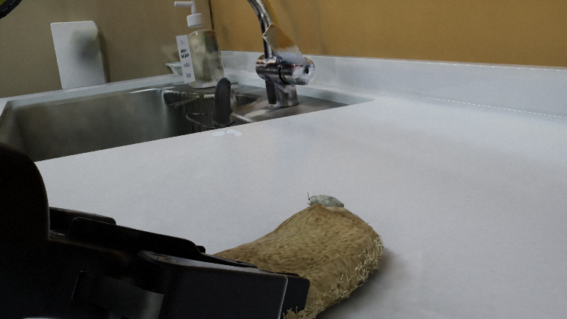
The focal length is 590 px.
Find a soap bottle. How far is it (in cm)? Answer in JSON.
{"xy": [206, 57], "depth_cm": 135.2}
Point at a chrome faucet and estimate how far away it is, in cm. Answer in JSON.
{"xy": [284, 77], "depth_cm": 90.9}
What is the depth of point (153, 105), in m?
1.504
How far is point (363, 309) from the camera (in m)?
0.265
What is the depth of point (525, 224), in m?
0.339
